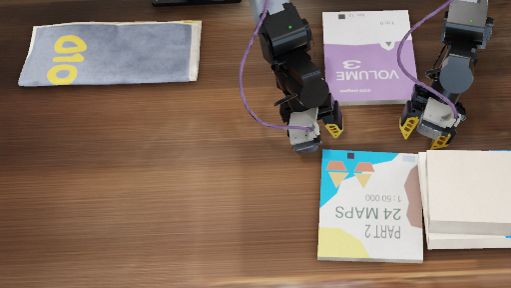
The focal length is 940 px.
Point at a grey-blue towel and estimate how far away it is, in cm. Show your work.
Pixel: (65, 57)
Endpoints: (28, 54), (199, 51)
Size in pixels = sqrt((199 - 28)^2 + (54 - 51)^2) = 171 px
Actual size ≈ 36.7 cm
Depth = focal length * actual size / size in pixels = 940 * 36.7 / 171 = 201.7 cm
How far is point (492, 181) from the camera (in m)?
1.64
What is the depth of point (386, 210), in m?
1.70
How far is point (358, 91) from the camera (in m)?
1.89
